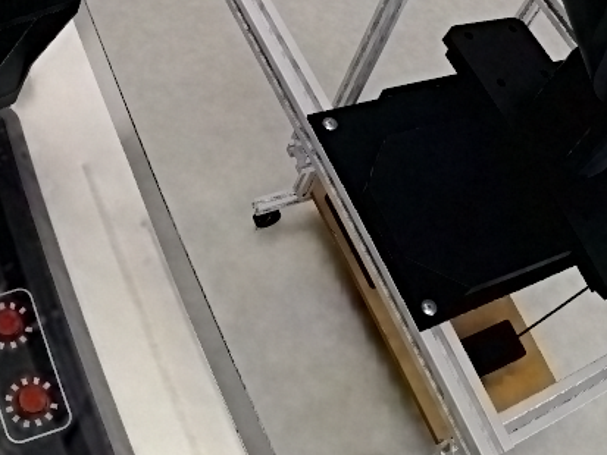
Between the spot at pixel (316, 154) and the spot at pixel (43, 144), the one that lies farther from the camera is the spot at pixel (316, 154).
Between the spot at pixel (303, 333) and the spot at pixel (143, 391), the one that lies farther from the camera is the spot at pixel (303, 333).
Between the spot at pixel (375, 187) and the spot at pixel (234, 121), the one that lies farther from the camera is the spot at pixel (234, 121).
The spot at pixel (594, 304) is at a depth of 126 cm.
Straight-line distance, the spot at pixel (43, 144) to the spot at pixel (234, 121): 90 cm.
Between the spot at pixel (375, 187) and the spot at pixel (303, 333), the distance is 72 cm.
The segment joining the spot at pixel (143, 391) and the spot at pixel (316, 154) has a length of 18 cm.
